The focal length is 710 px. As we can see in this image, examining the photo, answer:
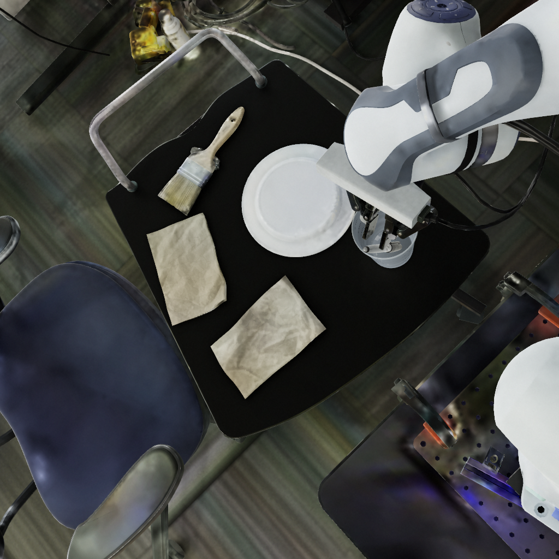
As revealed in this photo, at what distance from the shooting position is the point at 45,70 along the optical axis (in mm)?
2140

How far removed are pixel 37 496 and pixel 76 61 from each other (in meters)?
1.256

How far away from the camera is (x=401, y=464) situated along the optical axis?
957 millimetres

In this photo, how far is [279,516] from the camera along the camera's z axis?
5.704ft

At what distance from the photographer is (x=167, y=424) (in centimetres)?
133.8

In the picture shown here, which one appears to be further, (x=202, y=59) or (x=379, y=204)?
(x=202, y=59)

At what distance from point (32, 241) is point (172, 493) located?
1131 mm

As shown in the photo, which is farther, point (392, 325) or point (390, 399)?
point (390, 399)

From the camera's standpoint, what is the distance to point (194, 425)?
1.336 m

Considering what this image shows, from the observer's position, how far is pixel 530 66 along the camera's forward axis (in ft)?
1.657

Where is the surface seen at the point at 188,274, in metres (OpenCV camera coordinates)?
(-0.149, -0.008, 1.166)

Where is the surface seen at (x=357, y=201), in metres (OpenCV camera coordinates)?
(0.105, -0.105, 0.954)

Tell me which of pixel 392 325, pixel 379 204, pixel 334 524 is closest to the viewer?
pixel 379 204

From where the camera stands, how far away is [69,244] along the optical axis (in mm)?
2036

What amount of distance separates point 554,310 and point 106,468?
86.8 cm

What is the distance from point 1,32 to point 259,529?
1.699 metres

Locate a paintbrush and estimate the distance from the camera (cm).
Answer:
(205,162), 119.4 cm

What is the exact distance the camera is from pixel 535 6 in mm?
513

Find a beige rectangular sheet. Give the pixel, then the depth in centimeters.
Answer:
(280,310), 111.2 centimeters
